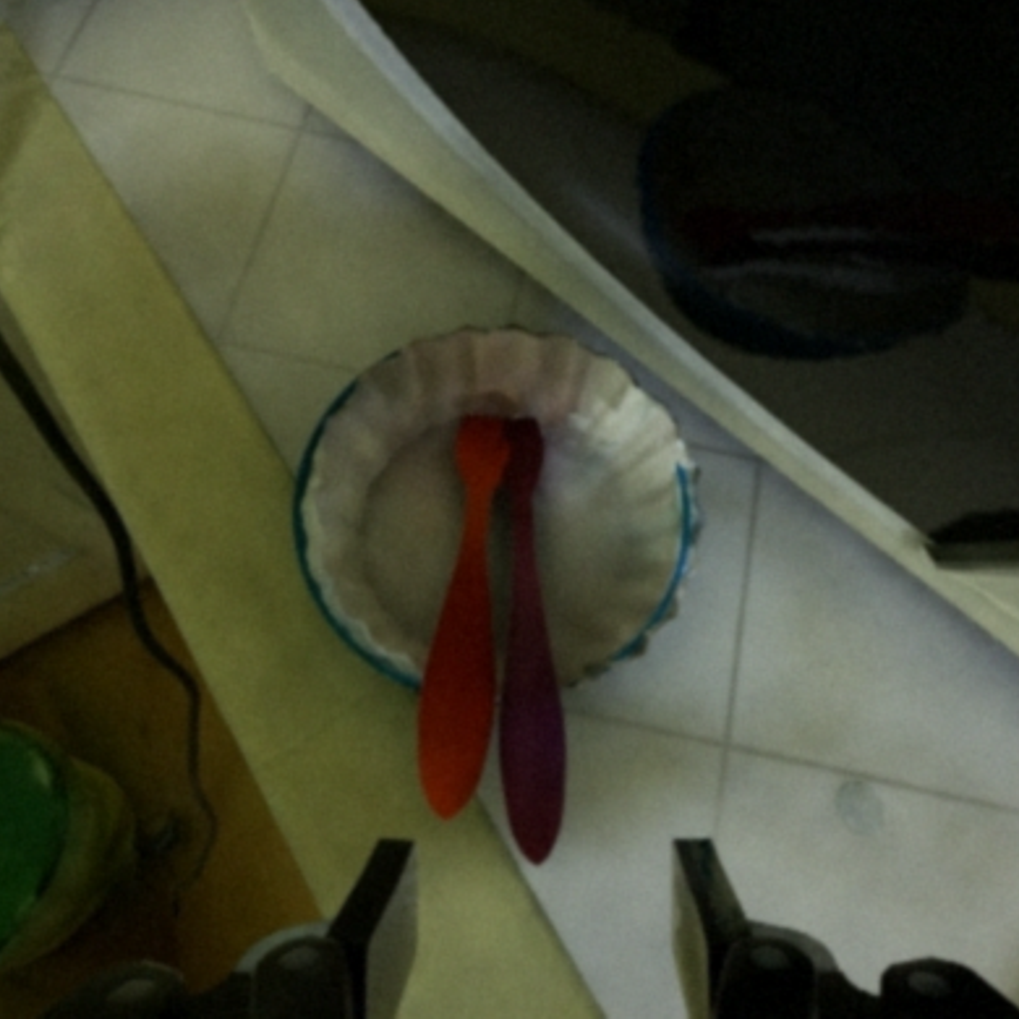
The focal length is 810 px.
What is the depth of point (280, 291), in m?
0.322
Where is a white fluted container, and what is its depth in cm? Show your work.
Location: (354, 513)
Edge pixels: (308, 487), (705, 523)
Size in the image = √((705 − 308)² + (523 − 487)²) = 399 px
True size ≈ 12.0 cm
Depth = focal length × true size ÷ size in the image = 810 × 12.0 ÷ 399 = 24.4 cm
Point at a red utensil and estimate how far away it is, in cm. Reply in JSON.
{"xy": [450, 766], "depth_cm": 20.8}
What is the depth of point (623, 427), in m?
0.270
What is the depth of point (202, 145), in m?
0.343
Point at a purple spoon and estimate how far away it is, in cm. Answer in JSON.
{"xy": [542, 748], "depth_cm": 21.3}
